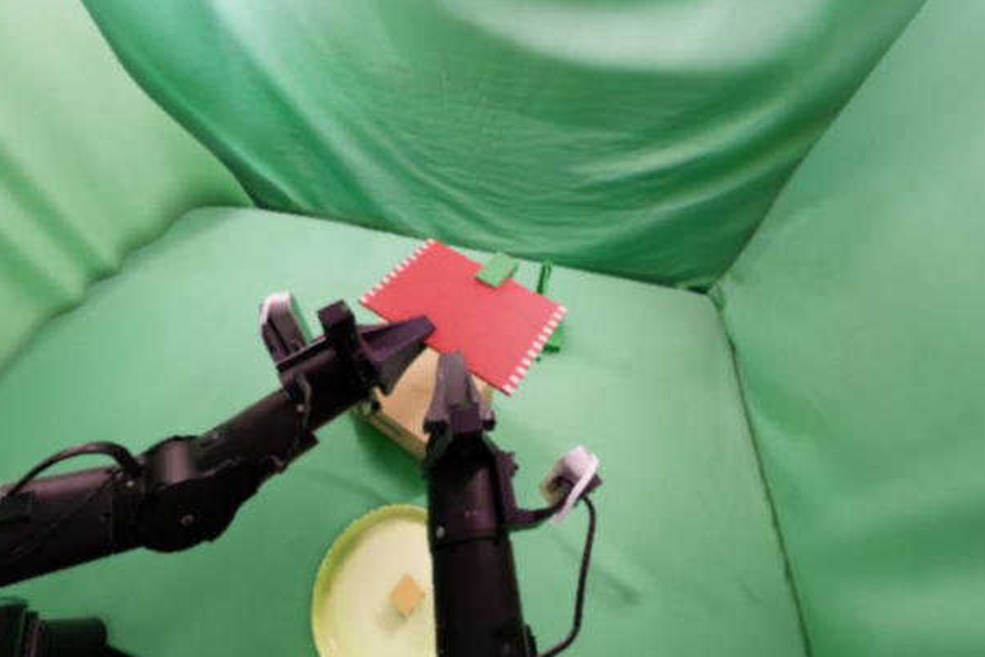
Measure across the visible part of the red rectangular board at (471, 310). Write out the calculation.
Physical size ≈ 17.8 cm
Edge pixels: (398, 265), (538, 352)
Apparent size = √((538 - 398)² + (352 - 265)²) = 165 px
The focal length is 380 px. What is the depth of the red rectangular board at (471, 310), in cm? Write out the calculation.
Distance = focal length × physical size / apparent size = 380 × 17.8 / 165 = 41.0 cm
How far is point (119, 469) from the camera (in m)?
0.25
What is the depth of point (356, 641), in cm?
44.7
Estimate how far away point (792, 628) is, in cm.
47.0
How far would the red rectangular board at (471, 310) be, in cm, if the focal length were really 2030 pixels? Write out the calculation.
Distance = focal length × physical size / apparent size = 2030 × 17.8 / 165 = 219.0 cm
